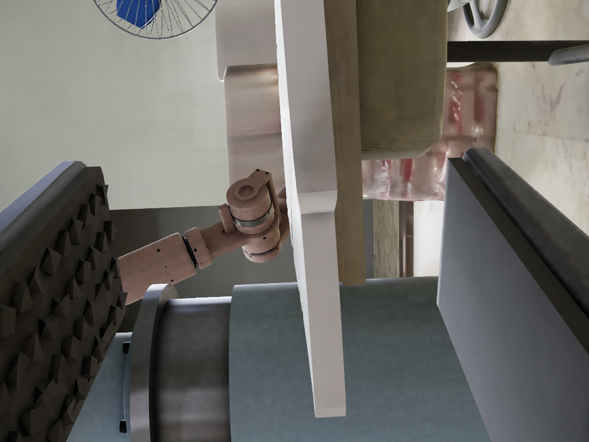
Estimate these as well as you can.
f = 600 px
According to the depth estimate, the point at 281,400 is 45 cm from the camera.
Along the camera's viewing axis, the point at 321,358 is 14 cm out.
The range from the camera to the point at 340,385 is 14 cm.
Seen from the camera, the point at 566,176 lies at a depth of 162 cm.
